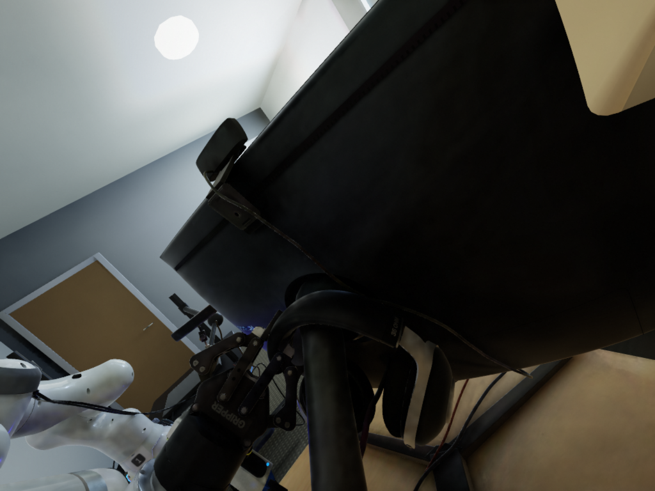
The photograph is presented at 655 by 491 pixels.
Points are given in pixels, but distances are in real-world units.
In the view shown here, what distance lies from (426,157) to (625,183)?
154mm

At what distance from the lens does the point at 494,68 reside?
0.572 feet

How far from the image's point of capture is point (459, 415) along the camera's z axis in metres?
0.45

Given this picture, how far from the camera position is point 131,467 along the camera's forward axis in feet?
2.33

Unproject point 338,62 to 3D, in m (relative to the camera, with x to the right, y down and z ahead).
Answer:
(0.009, -0.152, 0.209)

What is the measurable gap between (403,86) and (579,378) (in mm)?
506

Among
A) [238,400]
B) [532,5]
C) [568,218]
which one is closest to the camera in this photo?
[532,5]

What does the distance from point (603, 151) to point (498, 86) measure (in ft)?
0.31

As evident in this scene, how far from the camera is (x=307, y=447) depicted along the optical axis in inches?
23.25

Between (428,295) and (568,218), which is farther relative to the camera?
(428,295)

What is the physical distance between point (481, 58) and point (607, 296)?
25.1 centimetres

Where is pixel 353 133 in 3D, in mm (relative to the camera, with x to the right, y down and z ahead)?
(23, -98, 220)

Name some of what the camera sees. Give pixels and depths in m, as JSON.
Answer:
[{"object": "black headphones", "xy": [410, 371], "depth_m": 0.246}, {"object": "black cable", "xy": [439, 459], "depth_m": 0.391}, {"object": "webcam", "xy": [226, 154], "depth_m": 0.288}]

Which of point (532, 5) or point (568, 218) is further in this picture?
point (568, 218)

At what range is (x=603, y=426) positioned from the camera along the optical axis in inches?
13.16

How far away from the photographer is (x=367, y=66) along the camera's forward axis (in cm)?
20.0

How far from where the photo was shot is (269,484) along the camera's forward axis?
0.30 metres

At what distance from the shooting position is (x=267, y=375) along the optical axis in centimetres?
26.9
